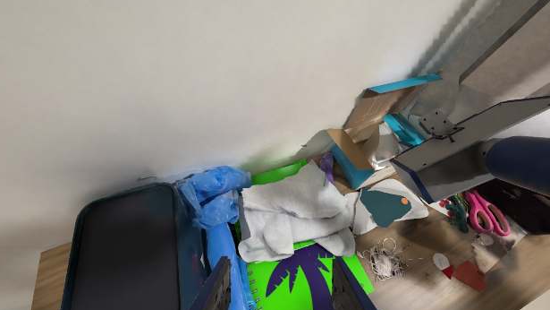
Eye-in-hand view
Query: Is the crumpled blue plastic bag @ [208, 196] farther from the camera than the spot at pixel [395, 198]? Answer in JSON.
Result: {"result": false}
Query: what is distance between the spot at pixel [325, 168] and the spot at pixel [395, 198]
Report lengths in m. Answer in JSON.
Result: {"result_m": 0.16}
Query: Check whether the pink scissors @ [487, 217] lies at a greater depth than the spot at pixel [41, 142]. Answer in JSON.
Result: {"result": true}
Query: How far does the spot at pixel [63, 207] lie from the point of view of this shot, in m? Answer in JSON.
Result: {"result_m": 0.29}
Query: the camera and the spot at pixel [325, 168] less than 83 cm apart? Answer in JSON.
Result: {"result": true}
